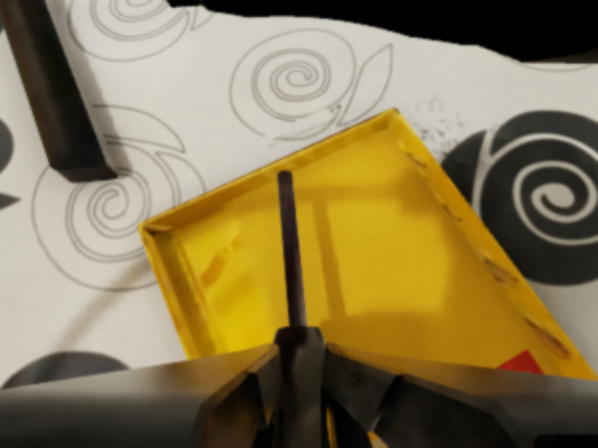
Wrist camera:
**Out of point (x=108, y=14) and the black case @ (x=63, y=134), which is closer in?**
The black case @ (x=63, y=134).

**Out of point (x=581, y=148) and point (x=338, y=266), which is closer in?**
Point (x=338, y=266).

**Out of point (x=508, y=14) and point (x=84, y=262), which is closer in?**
Point (x=508, y=14).

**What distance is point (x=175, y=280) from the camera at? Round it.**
13 cm.

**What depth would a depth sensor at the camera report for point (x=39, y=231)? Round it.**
14 cm.

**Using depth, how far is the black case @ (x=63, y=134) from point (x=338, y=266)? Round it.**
11 cm.

